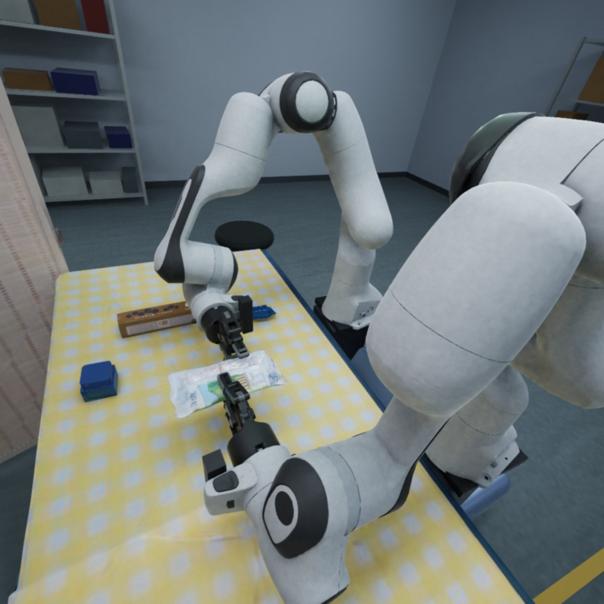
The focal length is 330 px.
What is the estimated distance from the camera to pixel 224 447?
687 mm

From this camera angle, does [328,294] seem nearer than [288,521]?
No

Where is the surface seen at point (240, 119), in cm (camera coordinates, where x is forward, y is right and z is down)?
(63.4, -11.8, -35.2)

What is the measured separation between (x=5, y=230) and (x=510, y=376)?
1.32m

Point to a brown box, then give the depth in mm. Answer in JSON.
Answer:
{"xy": [166, 316], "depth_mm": 917}

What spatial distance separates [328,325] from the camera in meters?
1.04

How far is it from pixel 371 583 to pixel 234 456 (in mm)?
321

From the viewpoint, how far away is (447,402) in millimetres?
254

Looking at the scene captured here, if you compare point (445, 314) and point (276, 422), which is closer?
point (445, 314)

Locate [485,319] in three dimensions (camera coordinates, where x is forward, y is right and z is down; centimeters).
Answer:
(21.8, 12.2, 1.2)

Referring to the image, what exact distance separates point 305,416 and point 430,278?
2.000 ft

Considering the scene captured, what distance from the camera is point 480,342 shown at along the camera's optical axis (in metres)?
0.22

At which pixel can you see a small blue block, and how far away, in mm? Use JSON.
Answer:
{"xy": [100, 385], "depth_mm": 723}

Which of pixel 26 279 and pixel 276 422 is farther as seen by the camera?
pixel 26 279

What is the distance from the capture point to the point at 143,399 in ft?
2.48

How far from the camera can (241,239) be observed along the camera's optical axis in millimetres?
1997

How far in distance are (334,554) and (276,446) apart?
0.506ft

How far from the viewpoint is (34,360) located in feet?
3.83

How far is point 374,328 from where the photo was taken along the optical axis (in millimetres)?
278
